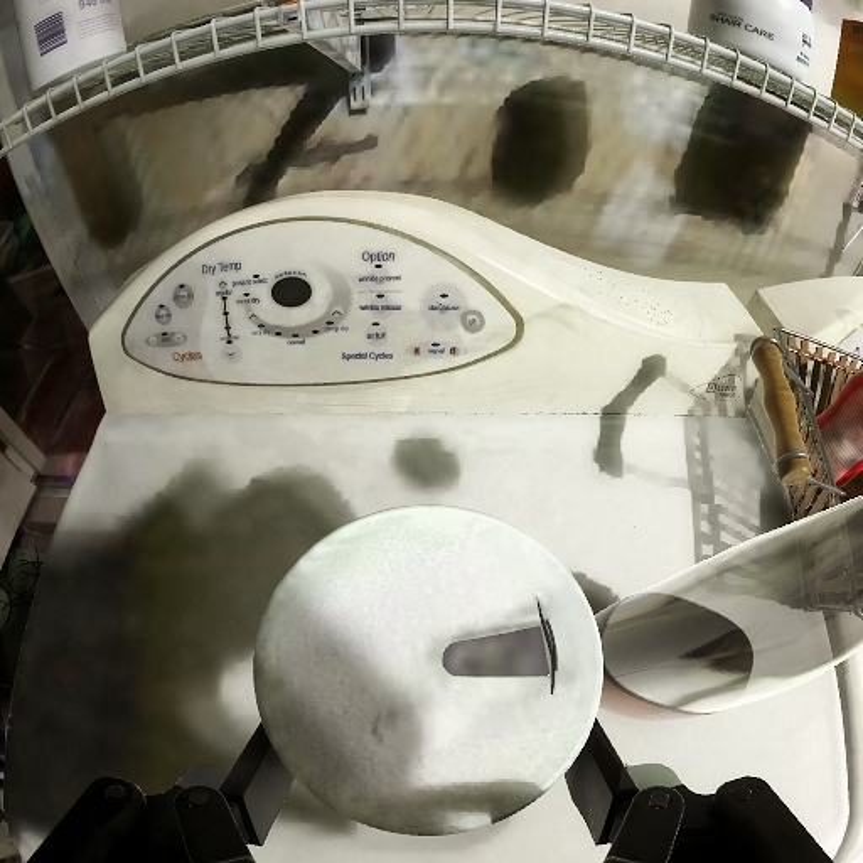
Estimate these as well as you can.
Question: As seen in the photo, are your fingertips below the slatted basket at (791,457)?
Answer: Yes.

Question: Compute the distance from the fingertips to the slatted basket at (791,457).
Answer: ~8.5 inches.

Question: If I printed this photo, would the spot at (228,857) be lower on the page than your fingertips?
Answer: Yes.

